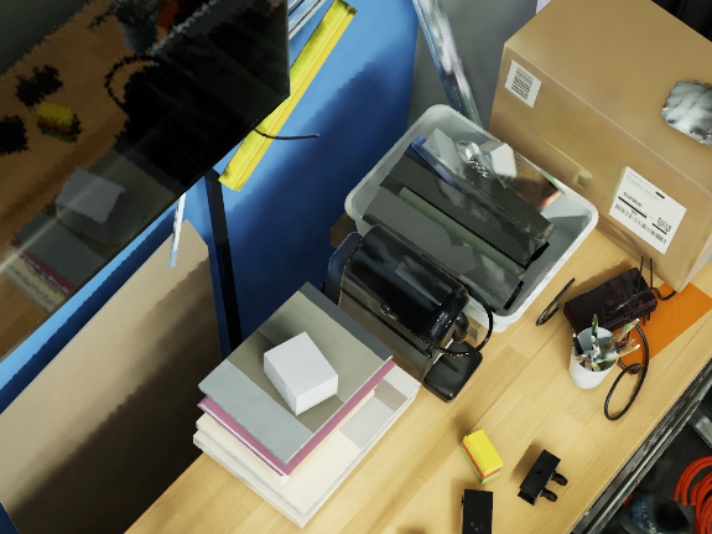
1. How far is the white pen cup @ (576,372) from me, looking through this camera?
About 2.16 m
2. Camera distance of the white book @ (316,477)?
About 2.05 m
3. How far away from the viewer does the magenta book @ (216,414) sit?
About 2.01 m
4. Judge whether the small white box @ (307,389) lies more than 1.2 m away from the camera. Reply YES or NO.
YES
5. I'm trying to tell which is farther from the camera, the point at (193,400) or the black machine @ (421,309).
The point at (193,400)
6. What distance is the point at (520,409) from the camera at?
About 2.18 m
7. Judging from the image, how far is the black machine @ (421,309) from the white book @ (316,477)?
About 0.30 m
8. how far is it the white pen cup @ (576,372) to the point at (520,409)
About 0.11 m
